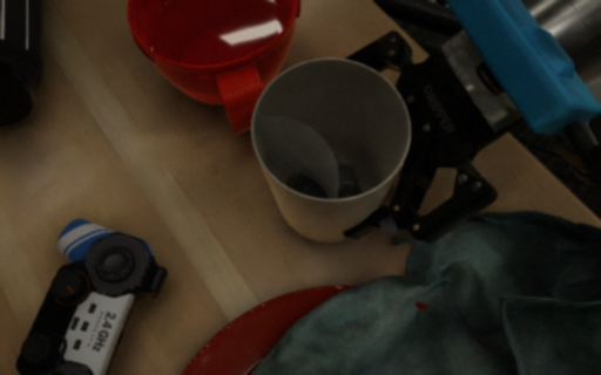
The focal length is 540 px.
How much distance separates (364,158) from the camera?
16.94 inches

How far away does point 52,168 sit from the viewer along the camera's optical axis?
462mm

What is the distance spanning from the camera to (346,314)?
1.220 feet

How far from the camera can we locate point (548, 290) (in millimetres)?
402

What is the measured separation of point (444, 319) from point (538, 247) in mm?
104

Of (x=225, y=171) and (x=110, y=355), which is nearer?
(x=110, y=355)

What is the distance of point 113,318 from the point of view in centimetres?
36.9

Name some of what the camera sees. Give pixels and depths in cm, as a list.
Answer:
- white cup [352,109]: 38.6 cm
- thin curved grey sheet [297,156]: 37.4 cm

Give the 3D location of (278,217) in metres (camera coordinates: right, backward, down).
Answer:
(-0.018, -0.438, 0.024)

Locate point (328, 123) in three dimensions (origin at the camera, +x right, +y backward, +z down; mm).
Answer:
(21, -410, -49)

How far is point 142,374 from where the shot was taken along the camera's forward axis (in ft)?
1.272

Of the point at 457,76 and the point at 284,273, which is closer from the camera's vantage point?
the point at 457,76

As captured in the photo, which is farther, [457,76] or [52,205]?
[52,205]

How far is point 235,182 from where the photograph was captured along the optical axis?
0.452 metres

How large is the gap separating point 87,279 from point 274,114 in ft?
0.572

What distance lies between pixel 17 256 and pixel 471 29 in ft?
1.229

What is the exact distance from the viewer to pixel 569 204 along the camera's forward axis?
436 millimetres

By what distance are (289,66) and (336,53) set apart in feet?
0.153
